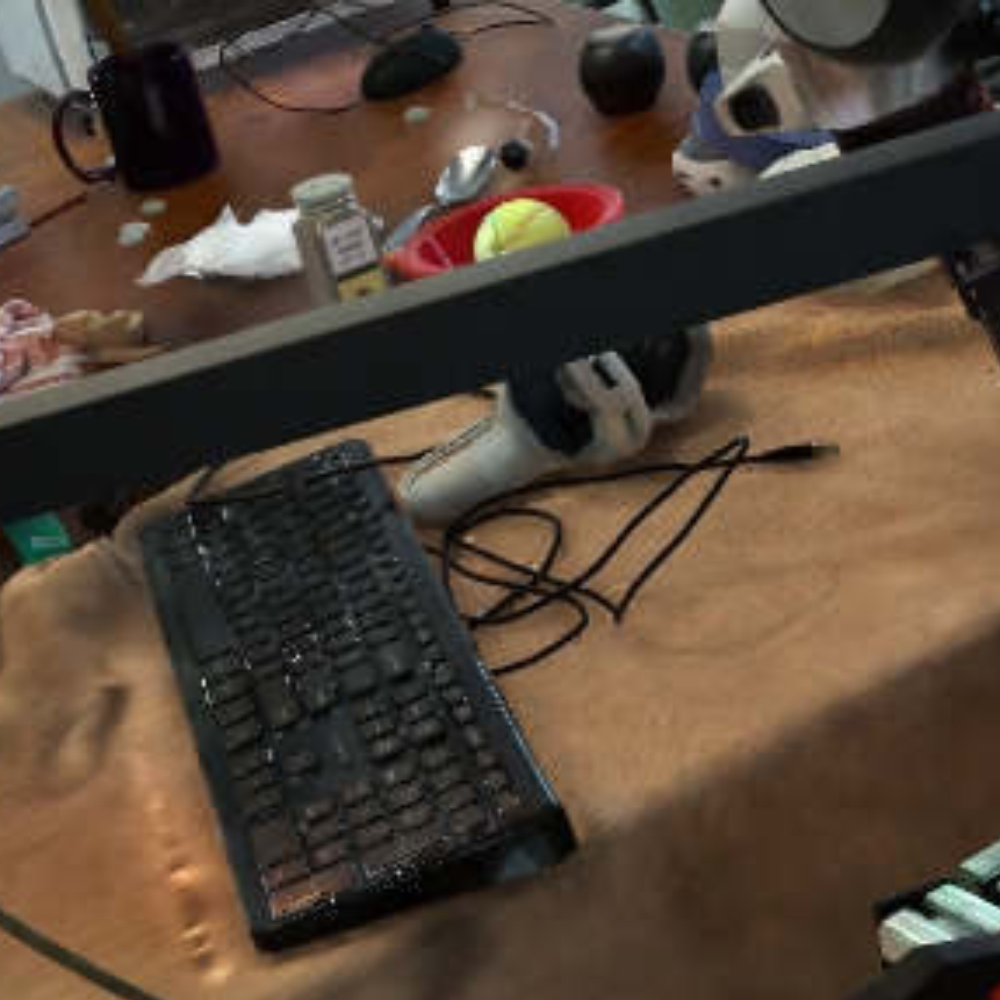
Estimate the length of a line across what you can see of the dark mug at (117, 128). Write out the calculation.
Physical size: about 12.4 cm
Edge pixels: (56, 148), (205, 101)
Size in pixels = sqrt((205 - 56)^2 + (148 - 101)^2) = 156 px
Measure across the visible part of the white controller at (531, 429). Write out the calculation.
Physical size: about 13.9 cm
Edge pixels: (404, 474), (641, 392)
Size in pixels = sqrt((641 - 404)^2 + (474 - 392)^2) = 251 px
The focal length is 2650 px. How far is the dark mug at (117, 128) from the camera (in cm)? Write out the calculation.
Distance from the camera = focal length * physical size / size in pixels = 2650 * 12.4 / 156 = 210.6 cm
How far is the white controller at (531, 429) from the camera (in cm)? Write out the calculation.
Distance from the camera = focal length * physical size / size in pixels = 2650 * 13.9 / 251 = 146.8 cm
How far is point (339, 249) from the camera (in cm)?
164.9
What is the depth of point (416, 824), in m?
1.108
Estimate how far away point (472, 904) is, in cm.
108.8
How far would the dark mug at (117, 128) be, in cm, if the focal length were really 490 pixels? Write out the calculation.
Distance from the camera = focal length * physical size / size in pixels = 490 * 12.4 / 156 = 38.9 cm
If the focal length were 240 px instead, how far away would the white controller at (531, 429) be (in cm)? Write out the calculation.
Distance from the camera = focal length * physical size / size in pixels = 240 * 13.9 / 251 = 13.3 cm
